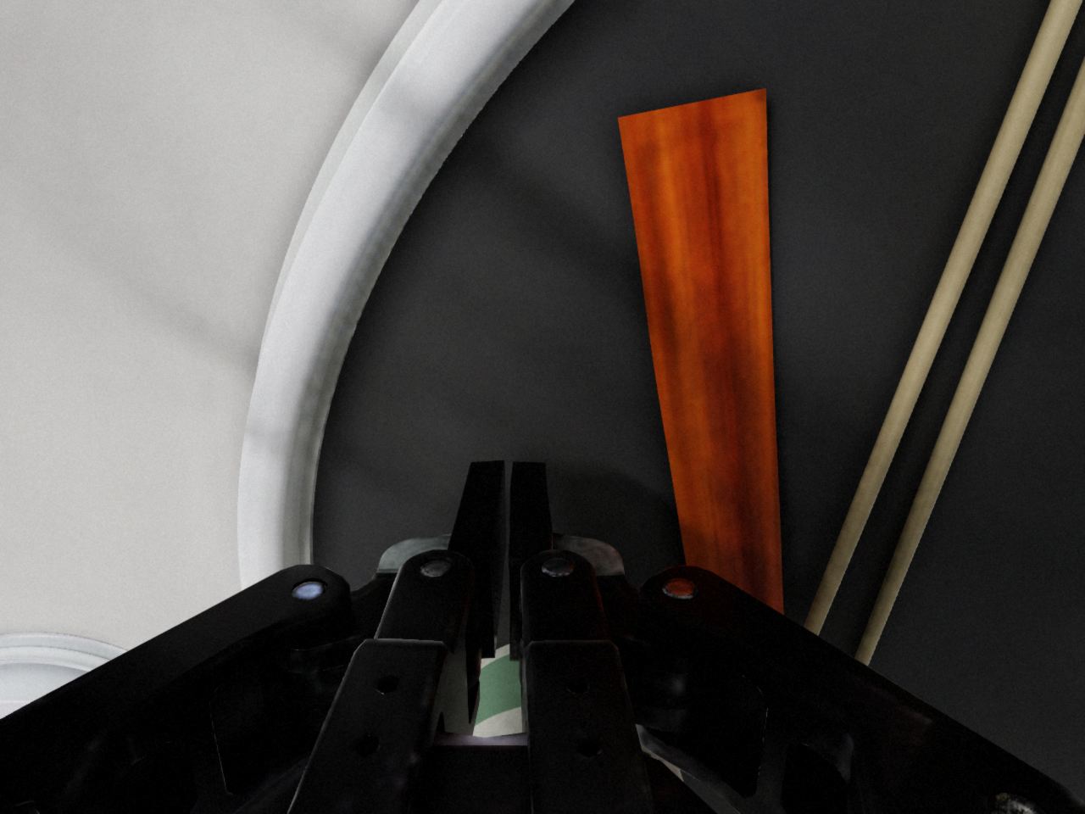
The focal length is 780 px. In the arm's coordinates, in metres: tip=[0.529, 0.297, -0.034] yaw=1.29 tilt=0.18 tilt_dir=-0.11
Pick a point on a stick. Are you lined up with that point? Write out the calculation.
Stick: pixel (1021, 108)
Where the gripper would land: (509, 444)
Offset right in the image ≈ 0.096 m
Offset up in the image ≈ 0.076 m
Image right, in the arm's axes = (cos(yaw), sin(yaw)) = (cos(1.29), sin(1.29)) = (0.277, 0.961)
Image up, in the arm's axes = (-sin(yaw), cos(yaw)) = (-0.961, 0.277)
Move = offset right × image right + offset up × image up = 0.096 × (0.277, 0.961) + 0.076 × (-0.961, 0.277) = (-0.046, 0.113) m
New position = tip + move = (0.529, 0.297) + (-0.046, 0.113) = (0.483, 0.410) m
Distance to move = √((-0.046)² + 0.113²) = 0.122 m
Lined up (within 0.02 m)? 0.122 ≥ 0.02, so no
